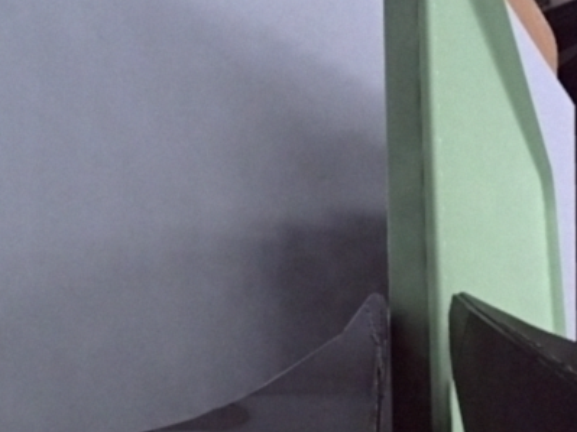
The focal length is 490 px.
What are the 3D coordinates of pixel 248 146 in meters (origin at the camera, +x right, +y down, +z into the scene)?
(-0.014, -0.027, 0.201)

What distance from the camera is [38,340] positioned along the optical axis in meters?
0.144

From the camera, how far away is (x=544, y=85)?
1.465 feet

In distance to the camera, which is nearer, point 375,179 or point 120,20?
point 120,20

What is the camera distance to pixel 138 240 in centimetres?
16.7

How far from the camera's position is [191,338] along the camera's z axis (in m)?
0.172

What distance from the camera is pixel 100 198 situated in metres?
0.162

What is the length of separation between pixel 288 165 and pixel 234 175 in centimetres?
2.8

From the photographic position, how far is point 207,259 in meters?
0.181

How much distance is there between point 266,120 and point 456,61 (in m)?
0.087

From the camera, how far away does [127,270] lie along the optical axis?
16.3 centimetres

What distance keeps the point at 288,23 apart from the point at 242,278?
0.116 m

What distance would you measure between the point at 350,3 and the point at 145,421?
21.5 centimetres

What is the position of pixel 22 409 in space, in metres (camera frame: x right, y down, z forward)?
(-0.068, 0.051, 0.139)

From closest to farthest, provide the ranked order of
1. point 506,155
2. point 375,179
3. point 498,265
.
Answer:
point 498,265
point 506,155
point 375,179

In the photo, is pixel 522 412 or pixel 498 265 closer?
pixel 522 412

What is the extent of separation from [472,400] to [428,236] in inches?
1.30

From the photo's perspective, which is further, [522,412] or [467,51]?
[467,51]

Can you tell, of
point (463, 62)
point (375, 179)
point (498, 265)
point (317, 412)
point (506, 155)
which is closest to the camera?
point (317, 412)

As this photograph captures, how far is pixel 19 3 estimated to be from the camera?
0.515 feet

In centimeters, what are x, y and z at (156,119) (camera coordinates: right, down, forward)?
(-4.2, -3.2, 17.8)

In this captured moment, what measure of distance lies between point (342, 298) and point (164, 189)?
0.304 feet

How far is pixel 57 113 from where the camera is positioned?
0.158 m
